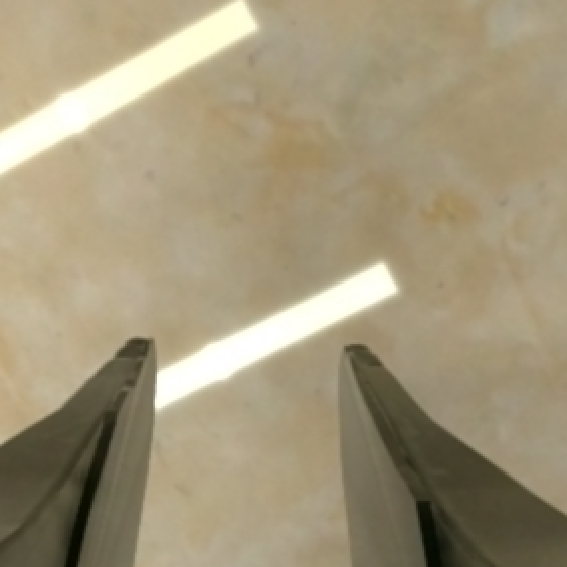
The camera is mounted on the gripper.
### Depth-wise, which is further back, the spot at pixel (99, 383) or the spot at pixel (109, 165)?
spot at pixel (109, 165)

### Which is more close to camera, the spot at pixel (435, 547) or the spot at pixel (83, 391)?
spot at pixel (435, 547)

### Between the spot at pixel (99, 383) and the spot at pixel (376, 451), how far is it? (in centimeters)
4.3

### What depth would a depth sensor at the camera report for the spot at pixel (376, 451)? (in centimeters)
10.6

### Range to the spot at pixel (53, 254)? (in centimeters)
22.4

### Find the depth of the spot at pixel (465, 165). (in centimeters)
22.2

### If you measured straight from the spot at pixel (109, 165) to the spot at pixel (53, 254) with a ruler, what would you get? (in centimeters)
3.3

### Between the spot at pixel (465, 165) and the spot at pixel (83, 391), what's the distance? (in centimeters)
14.6

